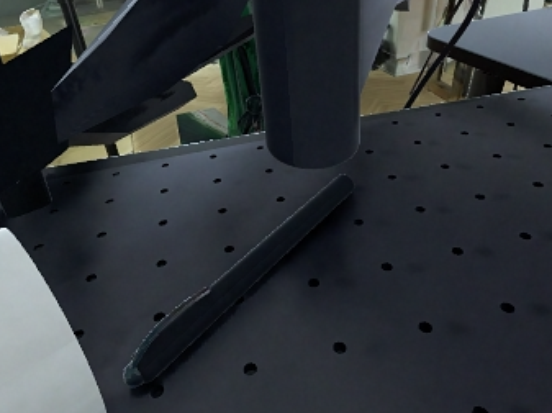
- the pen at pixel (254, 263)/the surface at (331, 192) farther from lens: the surface at (331, 192)
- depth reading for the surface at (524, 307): 15 centimetres
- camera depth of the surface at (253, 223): 20 centimetres
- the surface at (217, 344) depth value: 15 centimetres
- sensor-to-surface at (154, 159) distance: 27 centimetres
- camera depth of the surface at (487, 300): 15 centimetres
